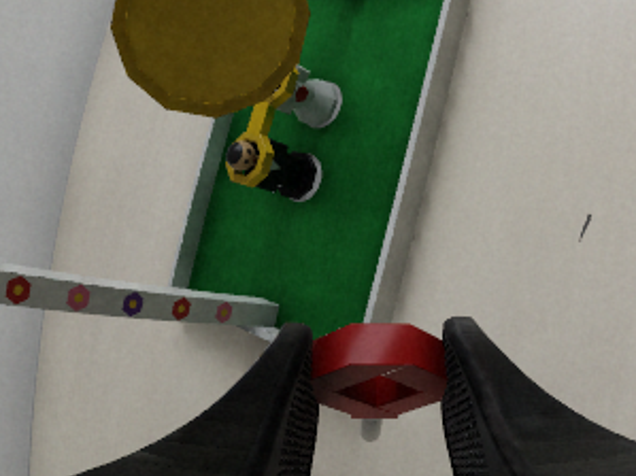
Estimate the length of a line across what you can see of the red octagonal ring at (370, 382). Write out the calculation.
True size ~ 2.7 cm
Opposite edges: (311, 382), (446, 382)
Size in pixels = 446 - 311 = 135 px
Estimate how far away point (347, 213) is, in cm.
33.2
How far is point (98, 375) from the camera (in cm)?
44.1
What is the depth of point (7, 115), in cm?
47.3
